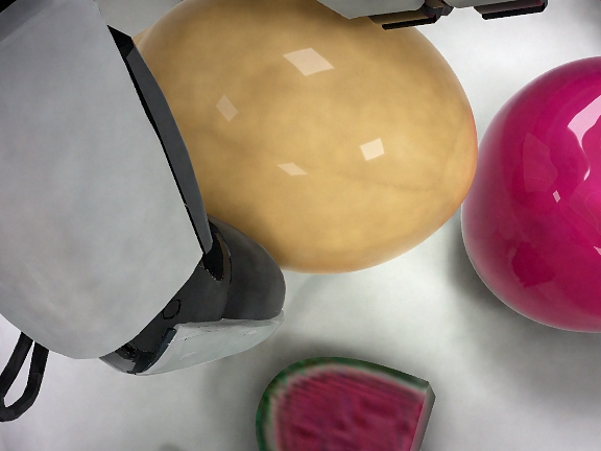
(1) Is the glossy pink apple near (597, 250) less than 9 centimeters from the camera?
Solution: no
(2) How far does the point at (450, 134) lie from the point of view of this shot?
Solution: 14.8 centimeters
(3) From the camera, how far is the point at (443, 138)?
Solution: 14.6 centimeters
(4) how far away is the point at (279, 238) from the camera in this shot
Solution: 14.8 centimeters
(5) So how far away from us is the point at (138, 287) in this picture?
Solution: 9.8 centimeters
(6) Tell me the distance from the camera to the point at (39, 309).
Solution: 9.1 centimeters
